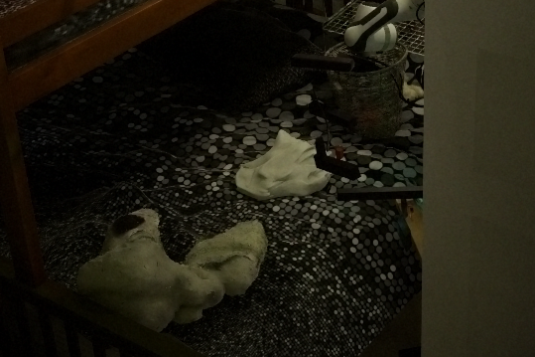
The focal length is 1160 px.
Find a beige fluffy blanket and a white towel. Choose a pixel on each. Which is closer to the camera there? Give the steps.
Beige fluffy blanket: at (110, 280), depth ≈ 293.9 cm
White towel: at (262, 182), depth ≈ 355.8 cm
Depths: 293.9 < 355.8
Closer to the camera: beige fluffy blanket
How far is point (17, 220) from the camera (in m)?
2.92
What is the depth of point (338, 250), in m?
3.42
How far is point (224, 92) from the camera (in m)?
4.09
